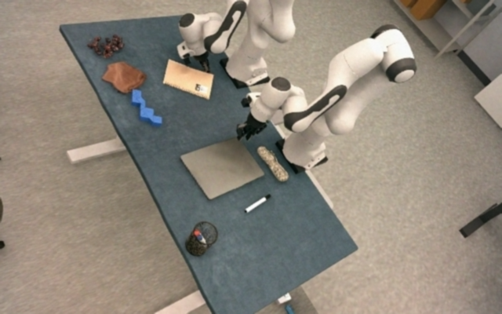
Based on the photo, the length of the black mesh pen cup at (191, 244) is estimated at thirteen centimetres.
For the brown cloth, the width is sixteen centimetres.
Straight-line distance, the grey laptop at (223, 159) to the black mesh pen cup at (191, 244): forty-four centimetres.
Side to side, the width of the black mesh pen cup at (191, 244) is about eight centimetres.
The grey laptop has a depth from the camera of one hundred ninety-one centimetres.
